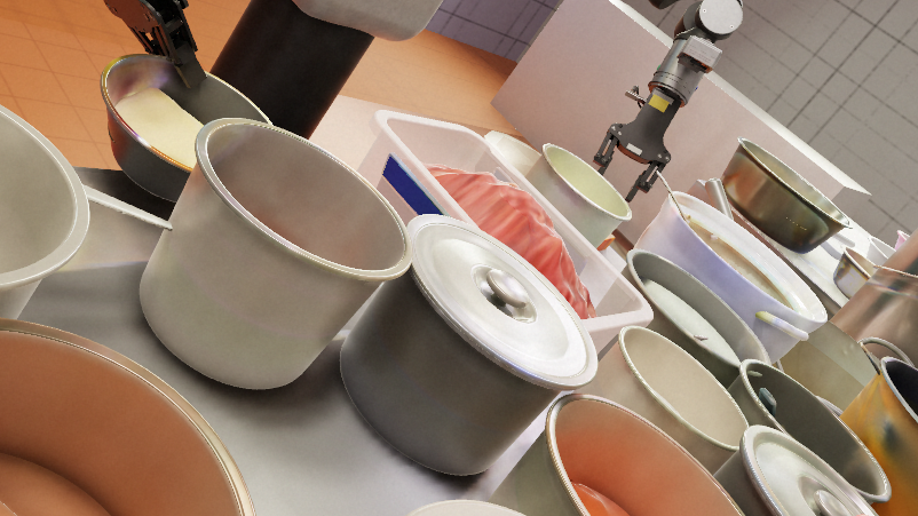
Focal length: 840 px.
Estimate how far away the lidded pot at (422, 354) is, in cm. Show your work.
Physical size ≈ 12.0 cm
Edge pixels: (355, 323), (516, 439)
Size in pixels = √((516 − 355)² + (439 − 323)²) = 198 px
Depth = focal length × physical size ÷ size in pixels = 840 × 12.0 ÷ 198 = 50.9 cm
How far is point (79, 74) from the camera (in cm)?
229.4
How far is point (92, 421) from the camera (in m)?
0.314
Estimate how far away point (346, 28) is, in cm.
84.3
